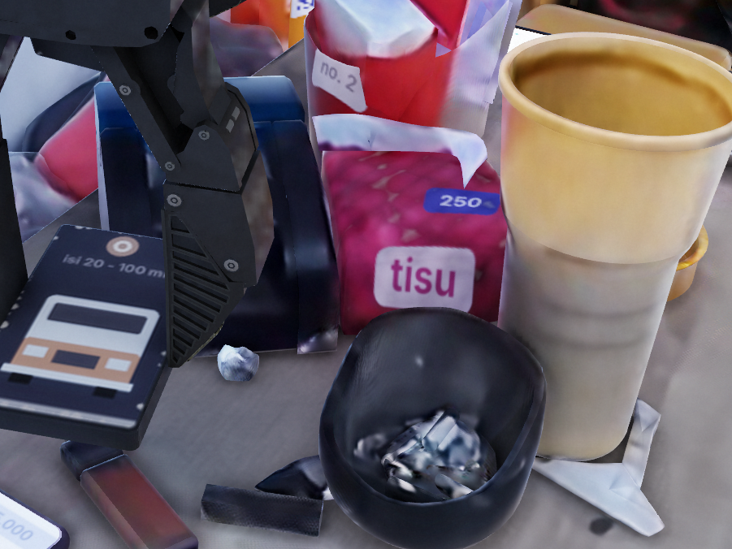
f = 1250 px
**How far off is the white scrap located at x=614, y=489 from whoever took this picture (cm)? Just the number.**
54.7

**Okay, the tall tapered cup located at x=601, y=247 versus the point at x=569, y=22: which one's closer to the camera?**
tall tapered cup located at x=601, y=247

**camera distance: the point at x=252, y=12 less than the black ashtray located at x=474, y=369?**
nope

**Tell me the distance from the viewpoint to the reddish-brown lighter located at x=160, y=525. Use cm. Just the number.**
50.4

**How far away does the point at x=515, y=395 sit from the point where this was shot (cm)? Just the number.**
53.8

**How far is the point at x=569, y=22 to the point at x=515, y=395 (cm)? Just the number.**
132.4

**Relative to the camera, is the point at x=205, y=46 nearer than the point at x=111, y=111?**
yep

**How far from the camera would you say the point at x=571, y=277 is (cm)? Just the number.**
50.8

